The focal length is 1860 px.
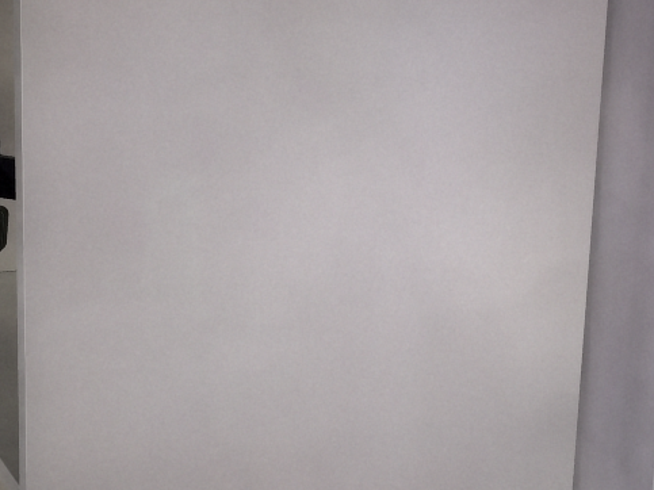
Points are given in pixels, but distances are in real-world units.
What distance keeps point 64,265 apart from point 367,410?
174mm

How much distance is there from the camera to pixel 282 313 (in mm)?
867

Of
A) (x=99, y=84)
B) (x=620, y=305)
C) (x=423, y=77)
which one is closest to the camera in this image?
(x=99, y=84)

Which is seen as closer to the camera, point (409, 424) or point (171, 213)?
point (171, 213)

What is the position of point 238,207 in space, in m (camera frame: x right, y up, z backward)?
(-0.040, 0.017, -0.844)

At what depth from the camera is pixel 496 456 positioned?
36.91 inches

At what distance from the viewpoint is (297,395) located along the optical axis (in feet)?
2.891

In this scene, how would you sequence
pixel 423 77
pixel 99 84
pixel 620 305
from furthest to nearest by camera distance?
pixel 620 305, pixel 423 77, pixel 99 84

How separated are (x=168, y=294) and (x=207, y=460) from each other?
86 millimetres

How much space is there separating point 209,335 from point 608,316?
0.236 m

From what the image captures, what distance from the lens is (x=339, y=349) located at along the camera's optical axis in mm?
884

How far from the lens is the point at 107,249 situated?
0.823 metres

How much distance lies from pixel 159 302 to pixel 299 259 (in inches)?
2.77

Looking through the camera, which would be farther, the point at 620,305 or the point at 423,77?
the point at 620,305

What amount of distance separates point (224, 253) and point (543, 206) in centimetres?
16.7

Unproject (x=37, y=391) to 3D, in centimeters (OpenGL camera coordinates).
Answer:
(-12.9, -6.6, -82.6)

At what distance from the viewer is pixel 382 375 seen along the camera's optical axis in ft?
2.946

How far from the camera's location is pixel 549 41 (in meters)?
0.888

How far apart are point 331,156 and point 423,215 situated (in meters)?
0.059

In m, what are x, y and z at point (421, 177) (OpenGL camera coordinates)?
(0.045, 0.032, -0.879)

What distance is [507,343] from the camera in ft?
3.027

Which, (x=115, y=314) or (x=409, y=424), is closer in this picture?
(x=115, y=314)

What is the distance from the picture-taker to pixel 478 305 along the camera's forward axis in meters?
0.910
